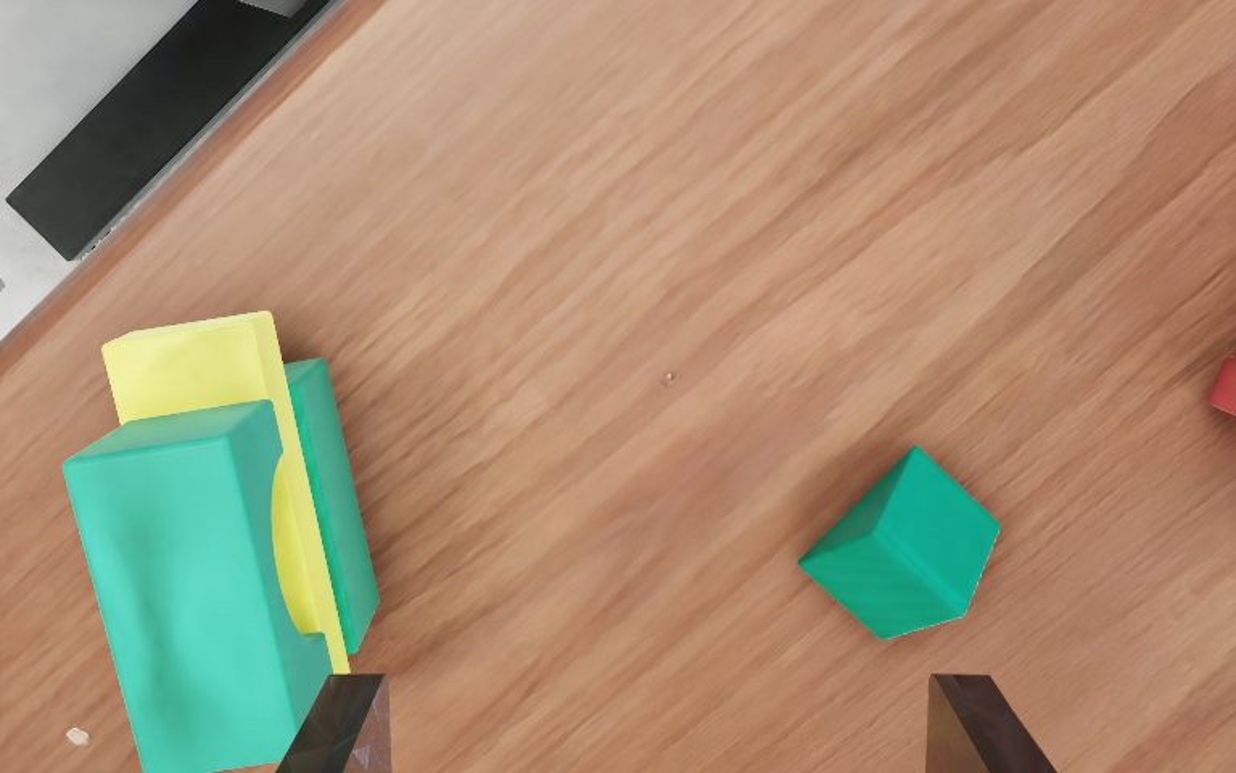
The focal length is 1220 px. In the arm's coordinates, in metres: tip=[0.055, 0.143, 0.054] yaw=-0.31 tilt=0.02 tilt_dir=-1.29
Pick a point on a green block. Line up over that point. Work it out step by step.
Green block: at (885, 569)
Where the gripper would land: (631, 462)
Error right in the image: about 0.056 m
Error up in the image: about -0.020 m
Image right, in the arm's axes = (cos(yaw), sin(yaw)) = (cos(-0.31), sin(-0.31)) = (0.952, -0.305)
Image up, in the arm's axes = (-sin(yaw), cos(yaw)) = (0.305, 0.952)
Move = error right * image right + error up * image up = 0.056 * (0.952, -0.305) + (-0.020) * (0.305, 0.952) = (0.047, -0.036) m
Target = tip + move = (0.055, 0.143) + (0.047, -0.036) = (0.102, 0.107) m
Length of the move = sqrt(0.047^2 + (-0.036)^2) = 0.059 m
Lined up before moving (within 0.02 m)? 0.059 >= 0.02, so no
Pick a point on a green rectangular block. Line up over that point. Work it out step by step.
Green rectangular block: at (353, 588)
Where the gripper would land: (631, 462)
Error right in the image: about -0.061 m
Error up in the image: about -0.022 m
Image right, in the arm's axes = (cos(yaw), sin(yaw)) = (cos(-0.31), sin(-0.31)) = (0.952, -0.305)
Image up, in the arm's axes = (-sin(yaw), cos(yaw)) = (0.305, 0.952)
Move = error right * image right + error up * image up = -0.061 * (0.952, -0.305) + (-0.022) * (0.305, 0.952) = (-0.065, -0.002) m
Target = tip + move = (0.055, 0.143) + (-0.065, -0.002) = (-0.010, 0.141) m
Length of the move = sqrt((-0.065)^2 + (-0.002)^2) = 0.065 m
Lined up before moving (within 0.02 m)? 0.065 >= 0.02, so no
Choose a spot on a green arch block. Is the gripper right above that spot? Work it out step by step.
Green arch block: at (218, 683)
Where the gripper would land: (631, 462)
Error right in the image: about -0.074 m
Error up in the image: about -0.017 m
Image right, in the arm's axes = (cos(yaw), sin(yaw)) = (cos(-0.31), sin(-0.31)) = (0.952, -0.305)
Image up, in the arm's axes = (-sin(yaw), cos(yaw)) = (0.305, 0.952)
Move = error right * image right + error up * image up = -0.074 * (0.952, -0.305) + (-0.017) * (0.305, 0.952) = (-0.076, 0.006) m
Target = tip + move = (0.055, 0.143) + (-0.076, 0.006) = (-0.021, 0.149) m
Length of the move = sqrt((-0.076)^2 + 0.006^2) = 0.076 m
Lined up (within 0.02 m)? 0.076 >= 0.02, so no
